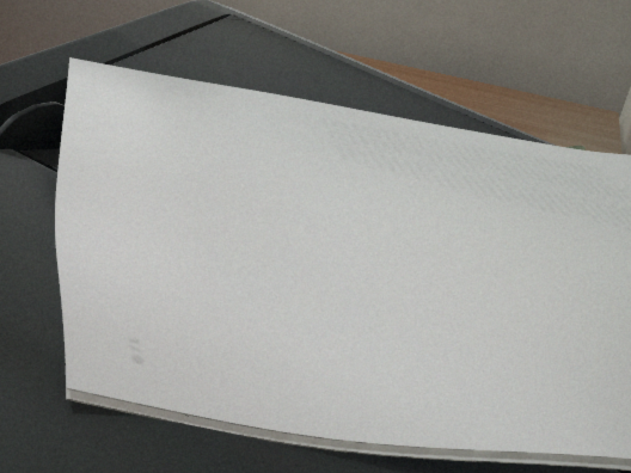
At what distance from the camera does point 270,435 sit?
0.466ft

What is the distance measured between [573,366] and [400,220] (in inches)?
3.20

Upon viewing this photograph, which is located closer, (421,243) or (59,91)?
(421,243)

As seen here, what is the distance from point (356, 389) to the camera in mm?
169

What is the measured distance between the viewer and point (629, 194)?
1.198 ft

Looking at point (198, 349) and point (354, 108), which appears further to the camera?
point (354, 108)

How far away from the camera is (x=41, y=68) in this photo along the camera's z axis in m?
0.285

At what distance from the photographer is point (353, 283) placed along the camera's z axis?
0.221 m

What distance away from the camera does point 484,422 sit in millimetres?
173

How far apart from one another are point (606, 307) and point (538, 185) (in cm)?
9.1

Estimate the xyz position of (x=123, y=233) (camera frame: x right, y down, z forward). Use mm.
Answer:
(-52, -1, 200)

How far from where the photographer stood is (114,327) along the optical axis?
152 mm

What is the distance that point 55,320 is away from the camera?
14.7 centimetres

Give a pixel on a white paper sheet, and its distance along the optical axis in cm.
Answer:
(264, 303), 19.3 cm

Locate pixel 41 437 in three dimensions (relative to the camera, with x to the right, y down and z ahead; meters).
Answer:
(-0.044, 0.032, 0.119)

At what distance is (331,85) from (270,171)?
116 mm

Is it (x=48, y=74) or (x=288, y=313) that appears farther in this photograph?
(x=48, y=74)

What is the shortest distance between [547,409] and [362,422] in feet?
0.190
